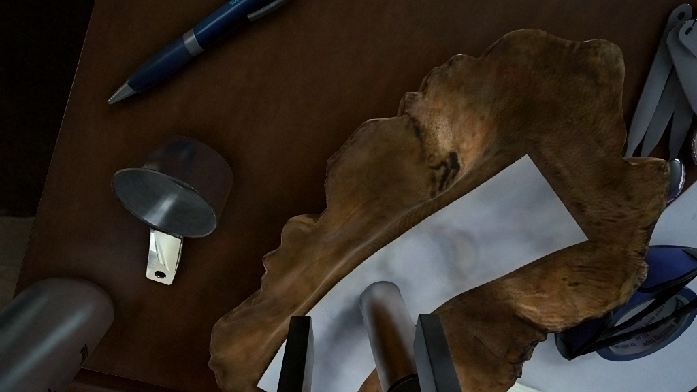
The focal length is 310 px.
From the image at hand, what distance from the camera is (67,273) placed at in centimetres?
21.0

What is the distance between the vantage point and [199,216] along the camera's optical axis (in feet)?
0.601

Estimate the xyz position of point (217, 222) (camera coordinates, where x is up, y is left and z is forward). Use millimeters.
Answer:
(-14, 69, 160)

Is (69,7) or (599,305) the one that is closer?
(599,305)

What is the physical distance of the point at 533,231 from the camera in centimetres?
20.2

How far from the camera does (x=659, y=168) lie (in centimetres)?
16.6

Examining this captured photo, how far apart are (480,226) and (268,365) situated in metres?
0.184

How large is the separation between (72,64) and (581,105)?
69.3 cm

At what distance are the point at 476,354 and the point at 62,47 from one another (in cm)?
71.7

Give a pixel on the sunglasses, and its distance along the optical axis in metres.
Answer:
(680, 270), 0.229 metres

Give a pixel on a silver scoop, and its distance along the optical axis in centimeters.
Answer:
(170, 194), 18.4 centimeters

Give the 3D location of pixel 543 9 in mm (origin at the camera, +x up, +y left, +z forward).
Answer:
(105, -110, 172)

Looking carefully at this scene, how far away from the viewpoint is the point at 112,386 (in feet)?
0.832

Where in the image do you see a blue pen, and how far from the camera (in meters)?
(166, 67), 0.154 meters

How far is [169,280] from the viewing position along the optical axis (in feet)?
0.715

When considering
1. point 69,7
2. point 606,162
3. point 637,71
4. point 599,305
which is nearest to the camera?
point 606,162

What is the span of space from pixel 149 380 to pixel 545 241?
0.337 meters

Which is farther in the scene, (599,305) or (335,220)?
(599,305)

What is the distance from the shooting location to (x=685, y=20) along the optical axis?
18.1 centimetres

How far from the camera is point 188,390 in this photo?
27.6 centimetres
